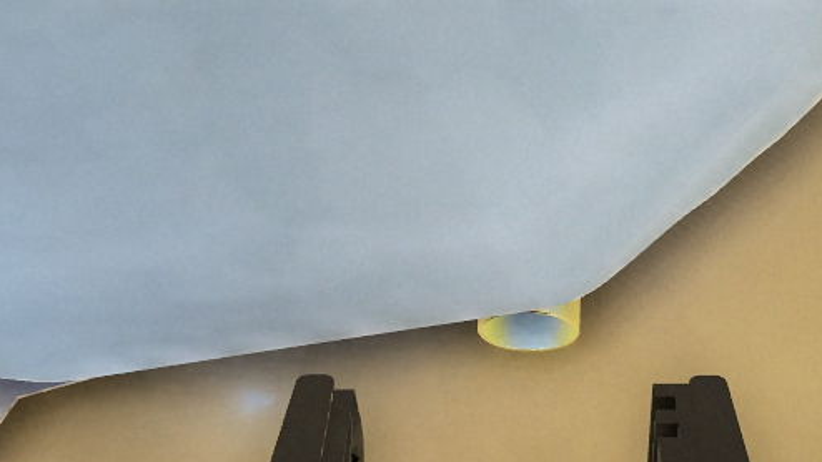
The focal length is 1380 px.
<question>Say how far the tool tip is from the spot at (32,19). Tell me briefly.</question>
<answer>Something like 7.3 cm.</answer>
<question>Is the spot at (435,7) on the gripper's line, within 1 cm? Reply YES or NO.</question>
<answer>NO</answer>
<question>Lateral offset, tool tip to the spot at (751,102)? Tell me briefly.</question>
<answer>3.0 cm to the right.</answer>
